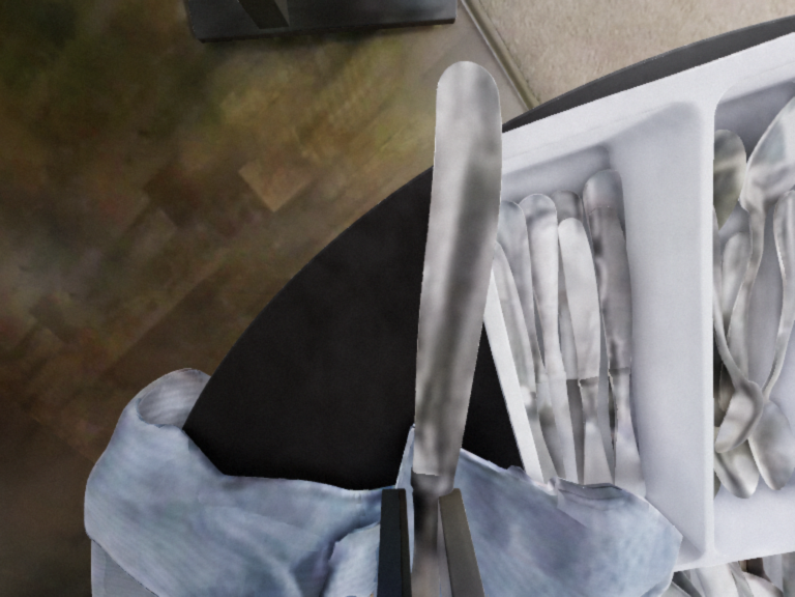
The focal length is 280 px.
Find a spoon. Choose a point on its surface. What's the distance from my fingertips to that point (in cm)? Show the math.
Where the fingertips would meet: at (420, 514), depth: about 8.6 cm
Spoon: at (775, 145), depth: about 14.6 cm
Forward = object depth - fingertip depth = 14.6 - 8.6 = 6.0 cm
Right of the fingertips: about 18.8 cm
Down from the fingertips: about -14.4 cm
Total distance = sqrt(forward^2 + right^2 + down^2) = sqrt(6.0^2 + 18.8^2 + (-14.4)^2) = 24.4 cm
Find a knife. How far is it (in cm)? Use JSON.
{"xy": [465, 86], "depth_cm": 6.1}
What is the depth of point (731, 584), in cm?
21.3
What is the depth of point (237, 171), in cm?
83.8
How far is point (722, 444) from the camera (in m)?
0.180
